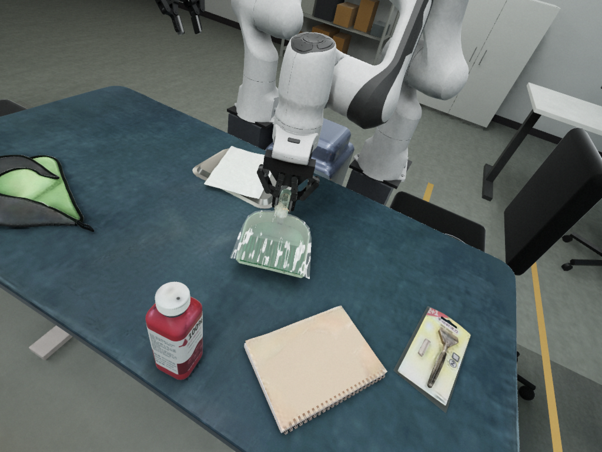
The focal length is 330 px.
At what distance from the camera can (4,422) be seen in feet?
3.361

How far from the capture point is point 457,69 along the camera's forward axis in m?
0.788

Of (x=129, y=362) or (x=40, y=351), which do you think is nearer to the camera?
(x=129, y=362)

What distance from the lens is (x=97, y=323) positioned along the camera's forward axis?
1.805 feet

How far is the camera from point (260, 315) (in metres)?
0.622

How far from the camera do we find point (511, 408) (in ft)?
1.921

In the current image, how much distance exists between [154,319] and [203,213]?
0.404m

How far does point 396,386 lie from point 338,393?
0.115m

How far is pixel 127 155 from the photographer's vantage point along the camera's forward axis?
35.23 inches

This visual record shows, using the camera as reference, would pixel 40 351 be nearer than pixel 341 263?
No

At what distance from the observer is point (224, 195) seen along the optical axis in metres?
0.854

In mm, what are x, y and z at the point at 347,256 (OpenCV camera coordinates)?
(110, 72, 781)

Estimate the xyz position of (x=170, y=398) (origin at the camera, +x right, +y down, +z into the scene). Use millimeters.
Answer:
(-197, 259, 492)

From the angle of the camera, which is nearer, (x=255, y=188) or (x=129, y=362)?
(x=129, y=362)

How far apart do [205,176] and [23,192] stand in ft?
1.281

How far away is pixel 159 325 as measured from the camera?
0.416 meters

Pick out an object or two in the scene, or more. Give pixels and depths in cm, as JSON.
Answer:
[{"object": "packaged razor", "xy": [444, 354], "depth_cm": 62.2}, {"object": "silver tray", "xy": [206, 165], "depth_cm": 90.6}, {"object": "green dustpan", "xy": [285, 244], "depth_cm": 66.8}, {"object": "white sheet", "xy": [233, 166], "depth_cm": 92.3}, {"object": "tan notebook", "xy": [330, 367], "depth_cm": 56.0}]

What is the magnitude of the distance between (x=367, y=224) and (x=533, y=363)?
133.7cm
